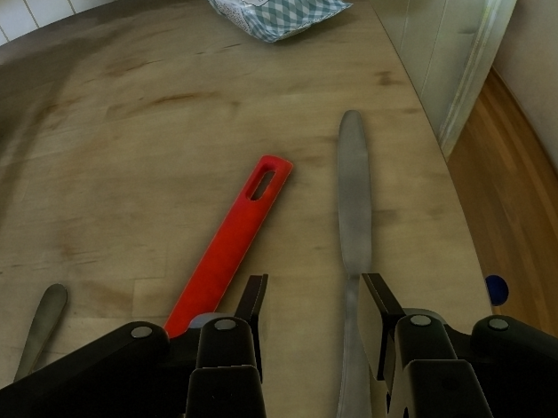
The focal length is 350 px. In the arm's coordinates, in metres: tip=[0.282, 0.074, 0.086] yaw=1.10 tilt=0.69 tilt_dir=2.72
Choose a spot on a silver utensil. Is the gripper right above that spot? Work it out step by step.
Silver utensil: at (30, 356)
Where the gripper would land: (312, 328)
Error right in the image ≈ -0.167 m
Error up in the image ≈ -0.033 m
Image right, in the arm's axes = (cos(yaw), sin(yaw)) = (cos(1.10), sin(1.10)) = (0.454, 0.891)
Image up, in the arm's axes = (-sin(yaw), cos(yaw)) = (-0.891, 0.454)
Move = error right * image right + error up * image up = -0.167 * (0.454, 0.891) + (-0.033) * (-0.891, 0.454) = (-0.046, -0.164) m
Target = tip + move = (0.282, 0.074) + (-0.046, -0.164) = (0.236, -0.090) m
Length of the move = sqrt((-0.046)^2 + (-0.164)^2) = 0.170 m
Lined up (within 0.02 m)? 0.170 >= 0.02, so no
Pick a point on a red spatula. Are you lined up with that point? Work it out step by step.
Red spatula: at (206, 273)
Where the gripper would land: (312, 328)
Error right in the image ≈ -0.056 m
Error up in the image ≈ 0.026 m
Image right, in the arm's axes = (cos(yaw), sin(yaw)) = (cos(1.10), sin(1.10)) = (0.454, 0.891)
Image up, in the arm's axes = (-sin(yaw), cos(yaw)) = (-0.891, 0.454)
Move = error right * image right + error up * image up = -0.056 * (0.454, 0.891) + 0.026 * (-0.891, 0.454) = (-0.049, -0.038) m
Target = tip + move = (0.282, 0.074) + (-0.049, -0.038) = (0.233, 0.036) m
Length of the move = sqrt((-0.049)^2 + (-0.038)^2) = 0.062 m
Lined up (within 0.02 m)? 0.062 >= 0.02, so no
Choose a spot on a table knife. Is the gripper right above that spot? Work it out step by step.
Table knife: at (353, 161)
Where the gripper would land: (312, 328)
Error right in the image ≈ 0.027 m
Error up in the image ≈ 0.104 m
Image right, in the arm's axes = (cos(yaw), sin(yaw)) = (cos(1.10), sin(1.10)) = (0.454, 0.891)
Image up, in the arm's axes = (-sin(yaw), cos(yaw)) = (-0.891, 0.454)
Move = error right * image right + error up * image up = 0.027 * (0.454, 0.891) + 0.104 * (-0.891, 0.454) = (-0.080, 0.071) m
Target = tip + move = (0.282, 0.074) + (-0.080, 0.071) = (0.202, 0.145) m
Length of the move = sqrt((-0.080)^2 + 0.071^2) = 0.107 m
Lined up (within 0.02 m)? 0.107 >= 0.02, so no
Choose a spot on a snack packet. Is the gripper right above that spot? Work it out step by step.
Snack packet: at (261, 8)
Where the gripper would land: (312, 328)
Error right in the image ≈ -0.038 m
Error up in the image ≈ 0.247 m
Image right, in the arm's axes = (cos(yaw), sin(yaw)) = (cos(1.10), sin(1.10)) = (0.454, 0.891)
Image up, in the arm's axes = (-sin(yaw), cos(yaw)) = (-0.891, 0.454)
Move = error right * image right + error up * image up = -0.038 * (0.454, 0.891) + 0.247 * (-0.891, 0.454) = (-0.237, 0.078) m
Target = tip + move = (0.282, 0.074) + (-0.237, 0.078) = (0.045, 0.152) m
Length of the move = sqrt((-0.237)^2 + 0.078^2) = 0.250 m
Lined up (within 0.02 m)? 0.250 >= 0.02, so no
